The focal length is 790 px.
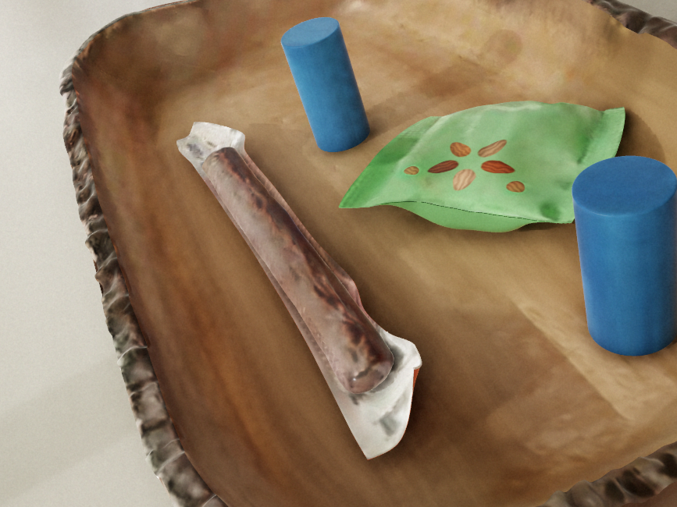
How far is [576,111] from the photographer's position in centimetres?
34.3

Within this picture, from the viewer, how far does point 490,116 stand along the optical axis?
352mm

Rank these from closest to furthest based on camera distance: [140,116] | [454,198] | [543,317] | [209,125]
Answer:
[543,317], [454,198], [209,125], [140,116]

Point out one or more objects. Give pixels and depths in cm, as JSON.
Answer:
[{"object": "brown long wrapped stick", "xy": [367, 403], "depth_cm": 26.4}, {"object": "green packet", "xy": [450, 154], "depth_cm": 33.7}, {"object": "blue cylinder block", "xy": [343, 118], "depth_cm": 39.5}]

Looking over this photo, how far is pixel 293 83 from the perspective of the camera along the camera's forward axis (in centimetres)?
48.1

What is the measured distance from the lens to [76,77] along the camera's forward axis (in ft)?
1.565

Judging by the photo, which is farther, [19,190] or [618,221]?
[19,190]

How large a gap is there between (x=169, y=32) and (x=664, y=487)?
17.36 inches

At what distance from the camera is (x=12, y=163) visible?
1.807 ft

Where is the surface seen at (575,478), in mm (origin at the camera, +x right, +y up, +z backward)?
(68, -65, -228)

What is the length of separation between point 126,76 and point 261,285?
246 mm

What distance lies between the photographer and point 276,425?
0.279m

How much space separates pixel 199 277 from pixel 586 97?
0.197m

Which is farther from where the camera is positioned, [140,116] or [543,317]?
[140,116]

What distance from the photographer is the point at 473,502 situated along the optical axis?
236 millimetres

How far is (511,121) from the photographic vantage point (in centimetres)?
34.3

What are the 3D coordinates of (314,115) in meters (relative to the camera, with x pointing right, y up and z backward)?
(-0.012, 0.069, -0.396)

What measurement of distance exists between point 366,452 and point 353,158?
188 millimetres
